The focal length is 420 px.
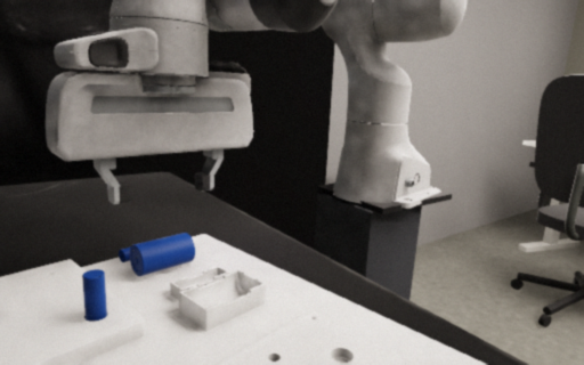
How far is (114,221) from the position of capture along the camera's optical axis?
59.3 cm

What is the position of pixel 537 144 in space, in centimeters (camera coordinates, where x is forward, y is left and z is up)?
(192.5, -113.3, 17.6)

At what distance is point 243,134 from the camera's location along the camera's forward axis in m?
0.460

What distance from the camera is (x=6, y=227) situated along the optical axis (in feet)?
1.809

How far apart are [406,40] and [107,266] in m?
0.566

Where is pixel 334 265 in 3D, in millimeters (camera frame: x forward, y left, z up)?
(489, -50, -97)

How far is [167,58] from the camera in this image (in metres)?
0.362

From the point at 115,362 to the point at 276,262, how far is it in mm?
221

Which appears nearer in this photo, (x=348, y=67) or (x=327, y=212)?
(x=348, y=67)

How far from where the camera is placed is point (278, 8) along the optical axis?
369 millimetres

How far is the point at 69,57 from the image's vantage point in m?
0.330

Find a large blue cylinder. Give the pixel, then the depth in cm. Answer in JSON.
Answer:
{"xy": [142, 253], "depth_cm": 41.1}

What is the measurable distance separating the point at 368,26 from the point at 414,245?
1.346ft

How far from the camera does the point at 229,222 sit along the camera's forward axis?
61.3 cm

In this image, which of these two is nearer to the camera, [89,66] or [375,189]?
[89,66]

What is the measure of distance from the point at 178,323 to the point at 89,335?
0.226 ft

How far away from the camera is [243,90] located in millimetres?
449

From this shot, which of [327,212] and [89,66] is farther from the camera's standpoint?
[327,212]
